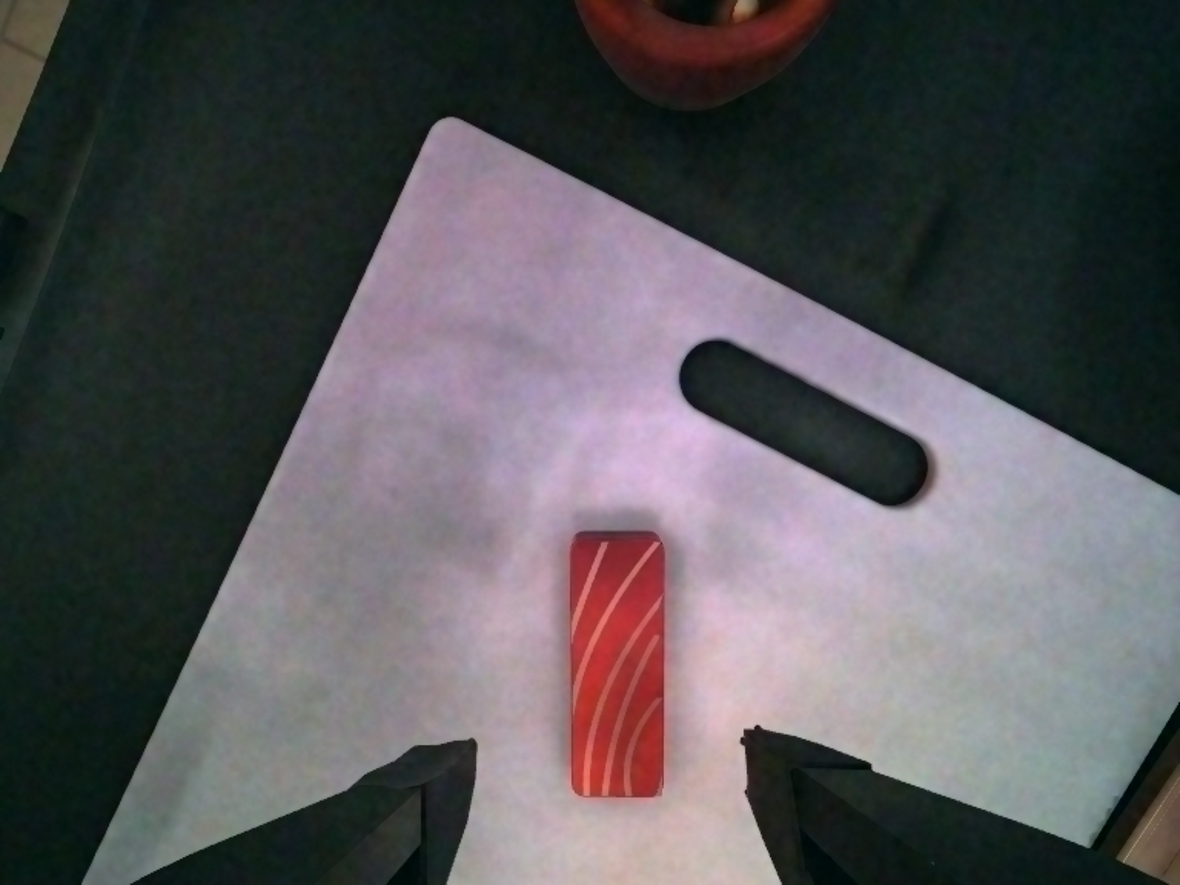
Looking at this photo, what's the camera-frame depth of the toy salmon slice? 149 mm.
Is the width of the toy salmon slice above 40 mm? Nope.
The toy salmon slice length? 77 mm.
